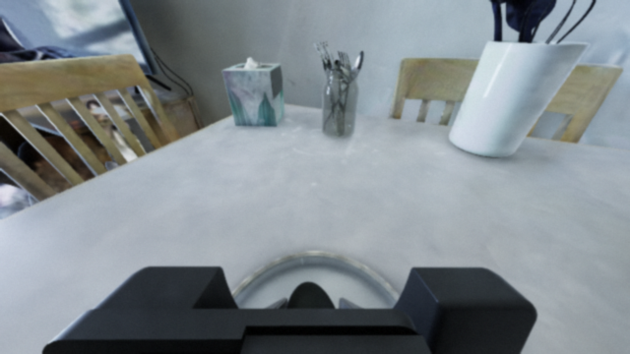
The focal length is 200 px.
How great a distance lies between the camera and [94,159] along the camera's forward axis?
2.042 feet

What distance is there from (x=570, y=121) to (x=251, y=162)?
27.88 inches

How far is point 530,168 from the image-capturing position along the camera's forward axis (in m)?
0.357

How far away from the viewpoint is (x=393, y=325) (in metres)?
0.033

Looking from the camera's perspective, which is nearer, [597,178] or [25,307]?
[25,307]

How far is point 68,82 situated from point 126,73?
0.145 m

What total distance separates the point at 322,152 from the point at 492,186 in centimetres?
28.9

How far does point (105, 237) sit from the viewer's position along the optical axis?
0.240 m

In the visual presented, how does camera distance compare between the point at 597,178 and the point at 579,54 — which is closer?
the point at 579,54

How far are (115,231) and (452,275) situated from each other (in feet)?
1.139

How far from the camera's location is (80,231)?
247 mm

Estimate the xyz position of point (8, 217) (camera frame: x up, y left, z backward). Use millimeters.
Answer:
(-55, 409, -265)

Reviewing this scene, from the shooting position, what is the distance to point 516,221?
25.8 centimetres

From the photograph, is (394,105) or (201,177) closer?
(201,177)

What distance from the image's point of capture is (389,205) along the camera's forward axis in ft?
0.930

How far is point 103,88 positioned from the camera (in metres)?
0.624

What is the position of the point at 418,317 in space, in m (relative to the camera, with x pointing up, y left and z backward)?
(-0.031, -0.023, -0.044)
